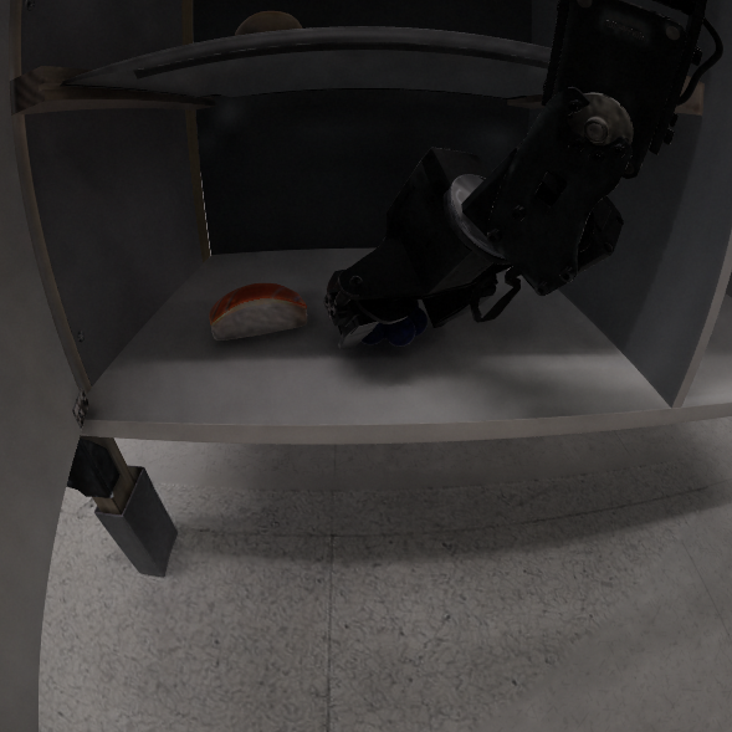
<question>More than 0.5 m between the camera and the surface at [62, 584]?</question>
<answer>No.</answer>
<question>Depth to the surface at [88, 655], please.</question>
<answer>Around 0.186 m.</answer>
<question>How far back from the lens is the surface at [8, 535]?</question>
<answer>Around 0.085 m.</answer>
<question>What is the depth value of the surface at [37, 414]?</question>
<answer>Around 0.126 m.</answer>
